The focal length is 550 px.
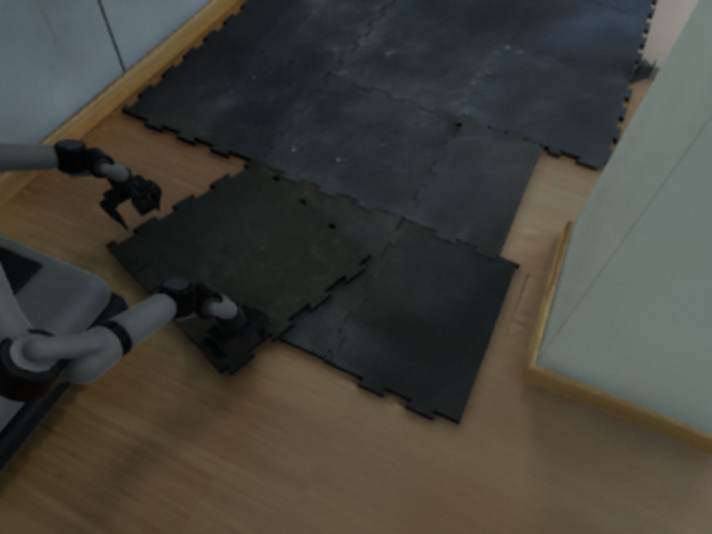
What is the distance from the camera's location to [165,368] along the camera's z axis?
126.7 centimetres

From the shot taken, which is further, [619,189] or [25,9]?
[25,9]

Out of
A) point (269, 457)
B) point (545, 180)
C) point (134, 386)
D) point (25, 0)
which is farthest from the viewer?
point (545, 180)

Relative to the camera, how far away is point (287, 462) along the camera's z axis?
1.154 metres

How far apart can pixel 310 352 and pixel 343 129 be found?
2.534 ft

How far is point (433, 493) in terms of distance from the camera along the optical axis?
1125 millimetres

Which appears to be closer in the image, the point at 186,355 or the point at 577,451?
the point at 577,451

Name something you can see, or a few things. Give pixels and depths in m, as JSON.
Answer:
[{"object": "dark interlocking floor tile", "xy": [257, 230], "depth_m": 1.460}, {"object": "grey interlocking floor tile", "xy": [230, 106], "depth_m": 1.766}, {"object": "dark grey floor tile", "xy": [419, 291], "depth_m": 1.387}]

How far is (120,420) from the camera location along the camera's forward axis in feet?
3.924

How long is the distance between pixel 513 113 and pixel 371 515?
4.357 ft

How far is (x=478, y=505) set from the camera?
3.655 feet

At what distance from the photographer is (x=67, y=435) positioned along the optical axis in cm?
117.5

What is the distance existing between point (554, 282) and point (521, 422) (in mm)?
363

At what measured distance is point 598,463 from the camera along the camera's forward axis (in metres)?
1.168

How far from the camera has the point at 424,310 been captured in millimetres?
1355

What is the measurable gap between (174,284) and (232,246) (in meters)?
0.409

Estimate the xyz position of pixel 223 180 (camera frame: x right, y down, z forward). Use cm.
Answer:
(-37.4, -24.5, 155.9)

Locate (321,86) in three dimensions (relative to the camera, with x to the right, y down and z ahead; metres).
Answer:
(-0.116, -0.605, 1.839)
